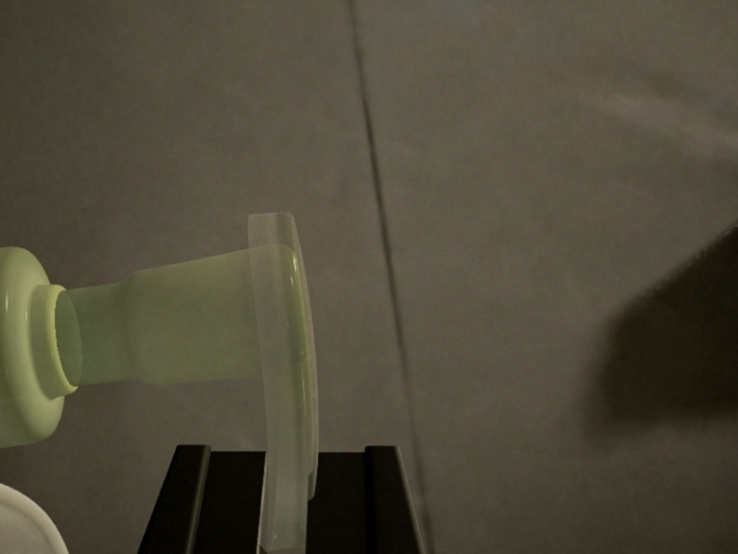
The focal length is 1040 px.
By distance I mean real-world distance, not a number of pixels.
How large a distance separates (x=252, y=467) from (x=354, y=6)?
544 mm

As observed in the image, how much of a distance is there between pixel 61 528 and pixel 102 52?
28.5 cm

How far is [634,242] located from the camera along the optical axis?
1.964ft

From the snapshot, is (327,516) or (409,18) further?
(409,18)

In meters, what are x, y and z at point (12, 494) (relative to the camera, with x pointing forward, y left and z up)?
(0.379, 0.131, -0.080)

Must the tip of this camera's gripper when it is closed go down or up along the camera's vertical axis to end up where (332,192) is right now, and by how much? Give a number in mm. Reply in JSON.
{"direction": "up", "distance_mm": 83}

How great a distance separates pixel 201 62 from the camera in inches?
24.95

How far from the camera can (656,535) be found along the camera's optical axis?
549 mm

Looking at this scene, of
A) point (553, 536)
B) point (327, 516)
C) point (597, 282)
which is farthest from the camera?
point (597, 282)

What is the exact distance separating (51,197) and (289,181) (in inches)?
5.53

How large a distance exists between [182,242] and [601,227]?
241 mm

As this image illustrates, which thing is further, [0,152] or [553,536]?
[0,152]

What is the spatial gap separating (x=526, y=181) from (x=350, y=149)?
0.343 ft

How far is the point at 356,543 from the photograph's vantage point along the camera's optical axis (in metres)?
0.124

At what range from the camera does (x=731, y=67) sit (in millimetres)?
633

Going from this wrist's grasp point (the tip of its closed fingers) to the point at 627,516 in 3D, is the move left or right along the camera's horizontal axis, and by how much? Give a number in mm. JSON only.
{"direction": "right", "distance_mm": 146}

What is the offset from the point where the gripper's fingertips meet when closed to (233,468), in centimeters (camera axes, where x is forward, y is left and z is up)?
(-0.7, 0.7, 0.9)

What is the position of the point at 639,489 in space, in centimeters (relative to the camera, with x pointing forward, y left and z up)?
(55.6, -14.3, -11.2)

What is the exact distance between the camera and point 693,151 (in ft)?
2.021

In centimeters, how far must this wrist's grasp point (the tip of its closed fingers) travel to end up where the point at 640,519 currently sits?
44.5

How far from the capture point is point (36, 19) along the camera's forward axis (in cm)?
64.3

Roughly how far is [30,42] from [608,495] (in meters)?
0.433

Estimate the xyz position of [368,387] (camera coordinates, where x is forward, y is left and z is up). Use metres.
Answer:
(0.572, 0.000, -0.060)

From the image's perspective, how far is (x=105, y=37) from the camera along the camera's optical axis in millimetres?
639

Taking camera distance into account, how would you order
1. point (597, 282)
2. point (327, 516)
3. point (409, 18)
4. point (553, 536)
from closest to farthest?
1. point (327, 516)
2. point (553, 536)
3. point (597, 282)
4. point (409, 18)

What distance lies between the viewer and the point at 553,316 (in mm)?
585

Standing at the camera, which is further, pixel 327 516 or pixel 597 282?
pixel 597 282
